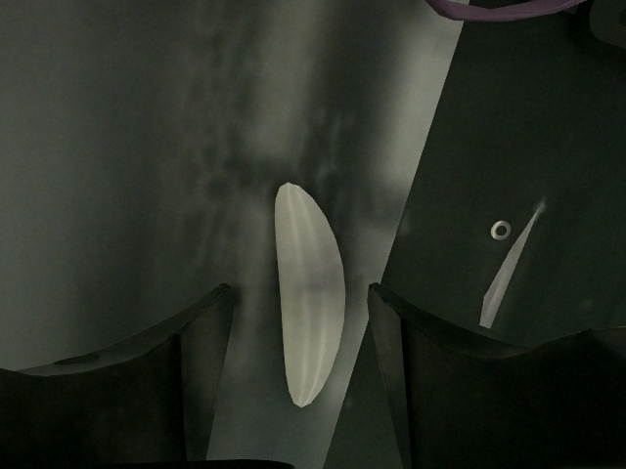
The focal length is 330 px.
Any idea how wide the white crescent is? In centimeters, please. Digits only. 3.1
